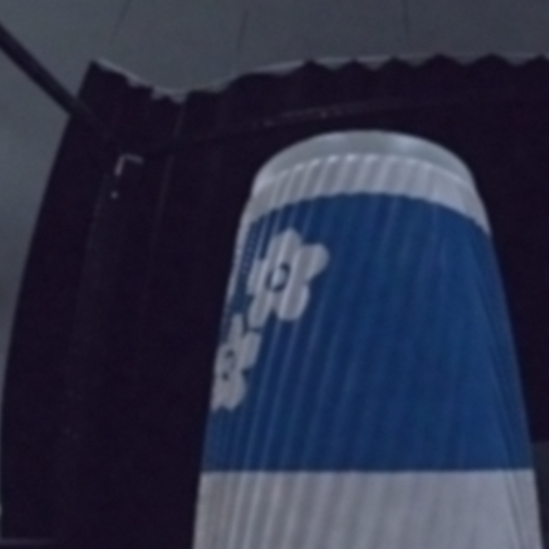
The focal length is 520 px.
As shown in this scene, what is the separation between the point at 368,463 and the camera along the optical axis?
0.074 meters

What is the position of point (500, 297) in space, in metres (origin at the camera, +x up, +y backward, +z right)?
(-0.004, -0.102, 0.047)

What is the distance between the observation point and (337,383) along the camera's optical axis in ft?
0.267

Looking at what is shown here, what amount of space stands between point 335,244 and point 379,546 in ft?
0.172

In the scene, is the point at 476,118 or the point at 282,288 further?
the point at 476,118

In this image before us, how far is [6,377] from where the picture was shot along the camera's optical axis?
149.0 centimetres

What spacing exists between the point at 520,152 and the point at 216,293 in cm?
114.1

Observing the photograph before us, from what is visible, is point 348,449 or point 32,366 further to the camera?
point 32,366

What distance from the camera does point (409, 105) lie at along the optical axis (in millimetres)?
1435

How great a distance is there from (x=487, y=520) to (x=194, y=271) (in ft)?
5.822

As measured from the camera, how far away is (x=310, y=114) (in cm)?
155.4

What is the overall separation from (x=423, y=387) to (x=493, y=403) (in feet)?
0.050

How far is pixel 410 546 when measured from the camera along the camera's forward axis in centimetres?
6.8

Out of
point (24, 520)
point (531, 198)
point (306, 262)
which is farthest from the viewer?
point (531, 198)

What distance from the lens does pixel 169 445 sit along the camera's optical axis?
1603mm

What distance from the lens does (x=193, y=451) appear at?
5.030 ft

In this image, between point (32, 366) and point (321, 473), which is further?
point (32, 366)

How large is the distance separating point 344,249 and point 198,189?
1.953 m

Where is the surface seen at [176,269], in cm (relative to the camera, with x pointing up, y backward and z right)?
(2.1, -186.6, -35.5)

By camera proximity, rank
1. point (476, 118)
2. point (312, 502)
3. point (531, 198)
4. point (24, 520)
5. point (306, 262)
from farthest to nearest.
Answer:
point (476, 118), point (531, 198), point (24, 520), point (306, 262), point (312, 502)

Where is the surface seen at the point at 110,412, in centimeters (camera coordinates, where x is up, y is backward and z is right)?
(-46.1, -170.7, -58.0)

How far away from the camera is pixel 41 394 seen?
1.555m

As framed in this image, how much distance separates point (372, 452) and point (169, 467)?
1.646 metres
